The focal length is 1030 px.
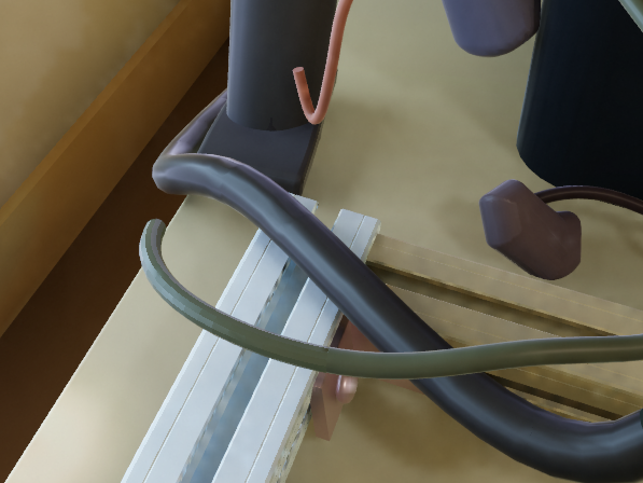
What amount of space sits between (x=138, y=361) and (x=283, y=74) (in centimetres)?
13.8

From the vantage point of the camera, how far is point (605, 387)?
343 millimetres

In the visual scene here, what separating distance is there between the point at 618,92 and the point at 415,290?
0.409ft

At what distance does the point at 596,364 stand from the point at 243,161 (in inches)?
6.75

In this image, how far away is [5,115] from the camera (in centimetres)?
116.9

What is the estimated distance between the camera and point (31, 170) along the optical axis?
4.188 ft

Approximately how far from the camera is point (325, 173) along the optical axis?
456 millimetres

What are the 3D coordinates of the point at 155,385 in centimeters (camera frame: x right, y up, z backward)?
(-5.9, -5.1, -36.7)

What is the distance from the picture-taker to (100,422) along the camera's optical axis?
35.4 centimetres

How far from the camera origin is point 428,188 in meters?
0.455

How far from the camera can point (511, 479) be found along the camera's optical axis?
356 millimetres

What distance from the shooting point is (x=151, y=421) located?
1.171 ft

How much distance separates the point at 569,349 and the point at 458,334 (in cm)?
14.2

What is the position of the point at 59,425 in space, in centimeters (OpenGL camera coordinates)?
(-9.0, -6.3, -35.2)

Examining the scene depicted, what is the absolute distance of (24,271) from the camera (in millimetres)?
1311

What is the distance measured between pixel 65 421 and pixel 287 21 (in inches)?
7.03

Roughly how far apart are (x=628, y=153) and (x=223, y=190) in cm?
17.7

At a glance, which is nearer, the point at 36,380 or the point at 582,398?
the point at 582,398

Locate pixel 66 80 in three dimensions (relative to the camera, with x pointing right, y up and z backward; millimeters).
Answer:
(-327, 206, -1289)
